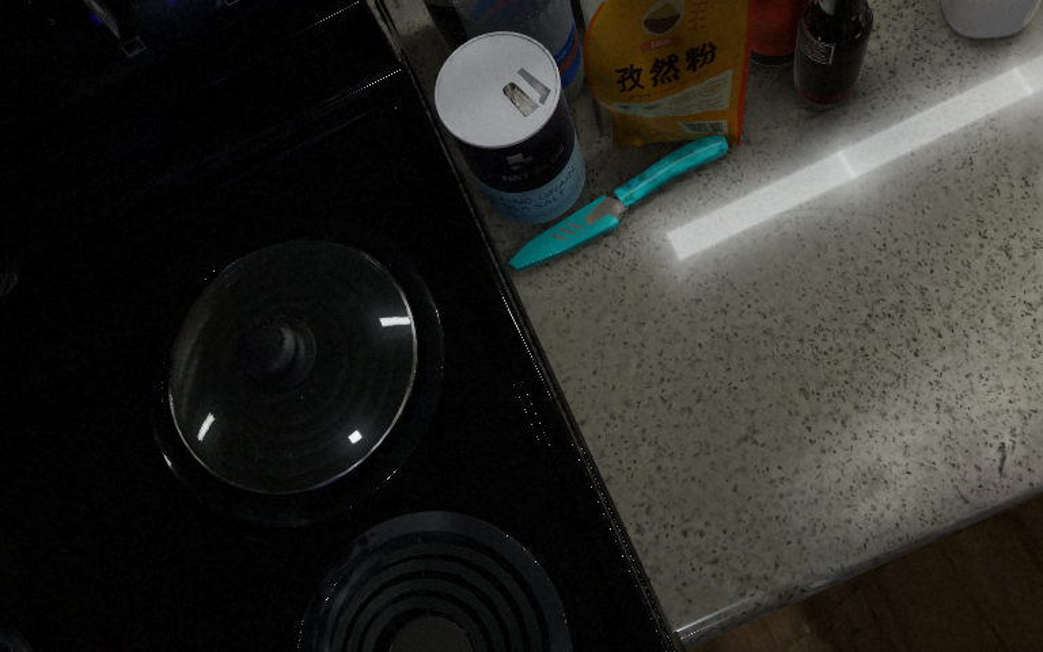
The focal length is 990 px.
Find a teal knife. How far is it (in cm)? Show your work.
Position in the image: (556, 243)
Edges: (513, 270), (725, 140)
Apparent span = √((725 - 513)² + (270 - 140)²) = 249 px
True span ≈ 19.0 cm
Distance from the camera = focal length · true span / apparent span = 990 · 19.0 / 249 = 75.5 cm
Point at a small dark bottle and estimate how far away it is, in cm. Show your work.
Position in the image: (833, 30)
Edges: (794, 52), (866, 52)
Apparent span = 866 - 794 = 72 px
True span ≈ 4.9 cm
Distance from the camera = focal length · true span / apparent span = 990 · 4.9 / 72 = 67.4 cm
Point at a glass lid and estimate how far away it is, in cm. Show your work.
Position in the image: (266, 367)
Edges: (197, 461), (388, 271)
Apparent span = √((388 - 197)² + (461 - 271)²) = 269 px
True span ≈ 19.1 cm
Distance from the camera = focal length · true span / apparent span = 990 · 19.1 / 269 = 70.3 cm
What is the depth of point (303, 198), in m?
0.78
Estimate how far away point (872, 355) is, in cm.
70.3
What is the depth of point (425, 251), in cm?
74.1
